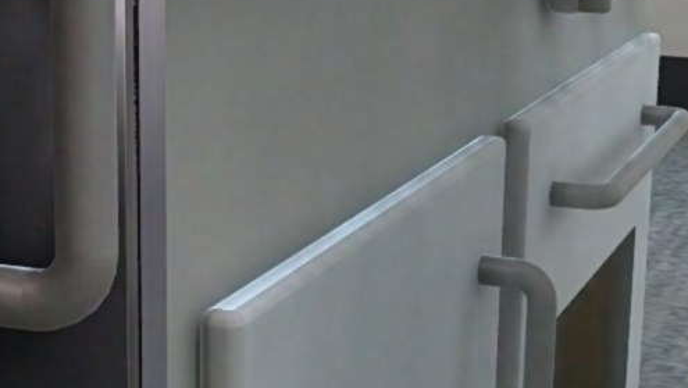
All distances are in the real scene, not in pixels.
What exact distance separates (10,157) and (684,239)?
1898 millimetres

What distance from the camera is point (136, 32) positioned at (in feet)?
1.124

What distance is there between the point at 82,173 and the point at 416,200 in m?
0.244

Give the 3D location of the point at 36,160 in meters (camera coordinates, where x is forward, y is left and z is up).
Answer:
(0.310, 0.053, 0.006)

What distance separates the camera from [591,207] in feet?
2.230

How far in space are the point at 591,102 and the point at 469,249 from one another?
0.191m

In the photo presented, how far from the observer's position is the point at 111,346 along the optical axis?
344mm

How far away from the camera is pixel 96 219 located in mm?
278

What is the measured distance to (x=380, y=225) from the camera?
481 mm

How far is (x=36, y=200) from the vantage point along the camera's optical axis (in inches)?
12.25

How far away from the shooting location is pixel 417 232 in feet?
1.688

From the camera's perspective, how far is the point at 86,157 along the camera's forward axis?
275mm

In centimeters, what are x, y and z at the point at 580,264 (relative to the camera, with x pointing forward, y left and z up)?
(75.4, -10.0, -3.0)

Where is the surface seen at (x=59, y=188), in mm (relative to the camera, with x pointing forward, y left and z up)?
(278, 44, 1)

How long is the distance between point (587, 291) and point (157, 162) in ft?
1.456

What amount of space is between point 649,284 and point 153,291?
5.316 feet

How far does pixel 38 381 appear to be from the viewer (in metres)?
0.317
